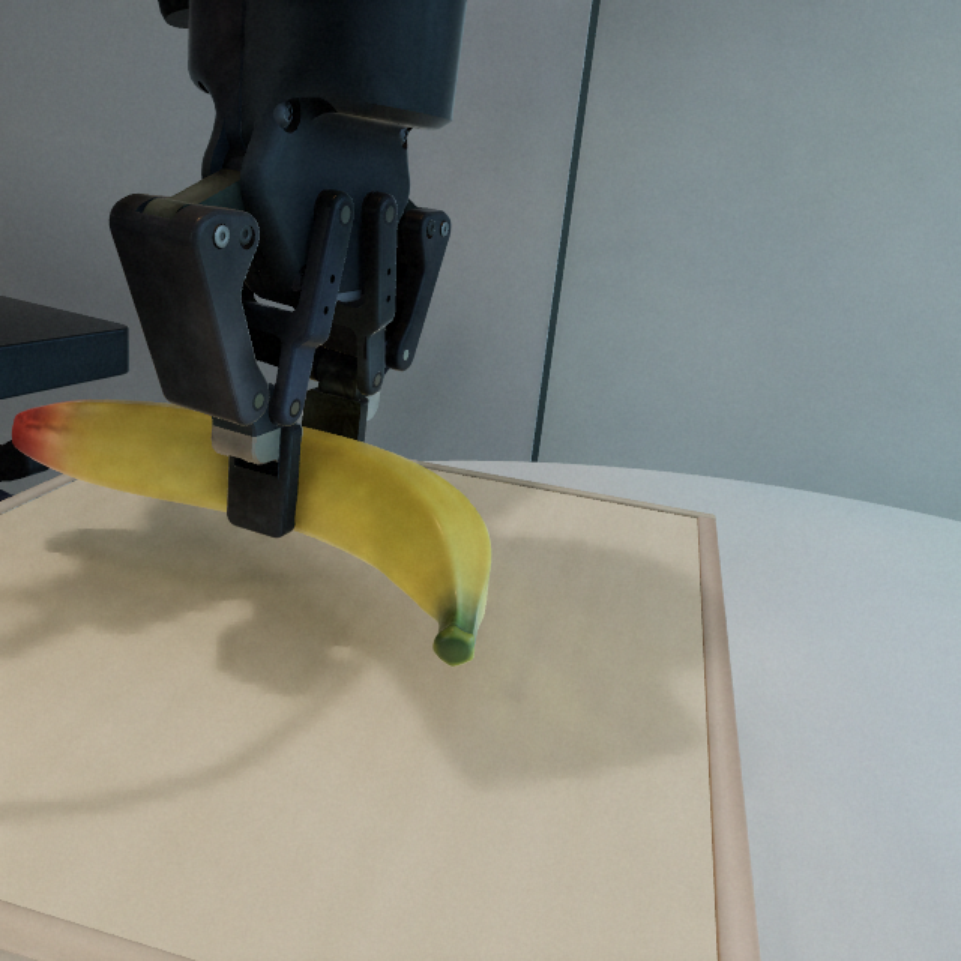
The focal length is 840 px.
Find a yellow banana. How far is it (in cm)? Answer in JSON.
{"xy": [445, 533], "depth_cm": 23.9}
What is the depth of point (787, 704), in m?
0.353
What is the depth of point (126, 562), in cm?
29.4
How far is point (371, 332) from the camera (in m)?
0.274
